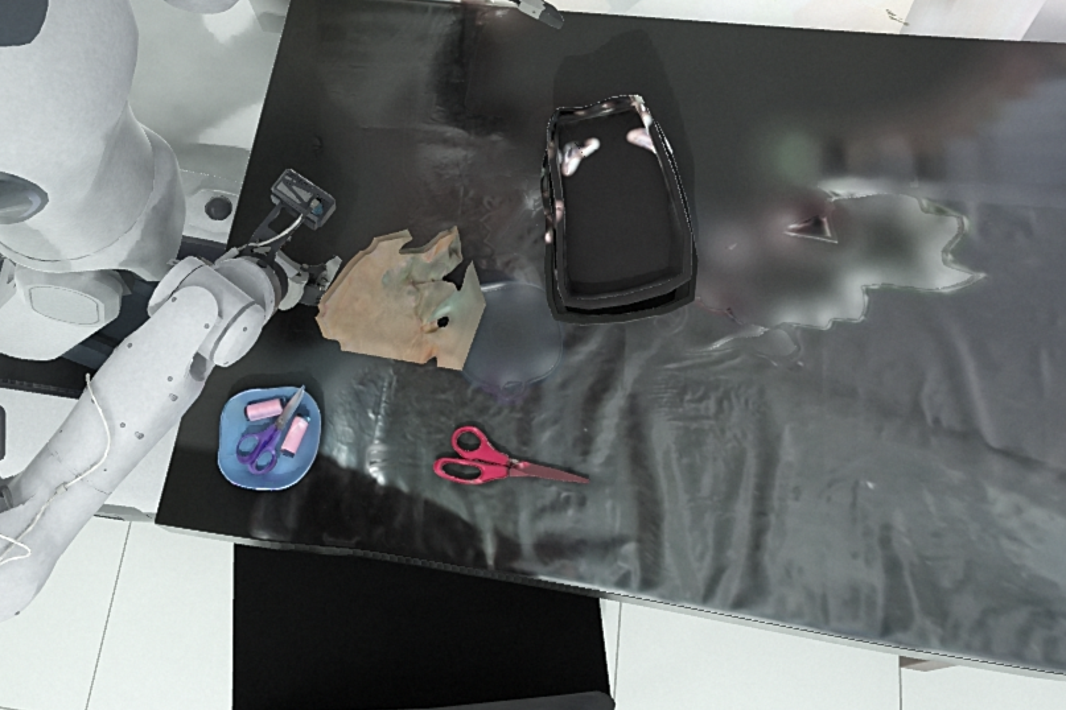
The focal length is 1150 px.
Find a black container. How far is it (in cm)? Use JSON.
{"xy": [620, 198], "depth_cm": 140.4}
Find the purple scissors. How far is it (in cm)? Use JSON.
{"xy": [276, 430], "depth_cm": 139.2}
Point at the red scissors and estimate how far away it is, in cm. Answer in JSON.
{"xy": [498, 458], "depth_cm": 134.8}
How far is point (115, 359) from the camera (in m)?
1.11
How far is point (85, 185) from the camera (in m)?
1.17
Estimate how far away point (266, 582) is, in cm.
164.0
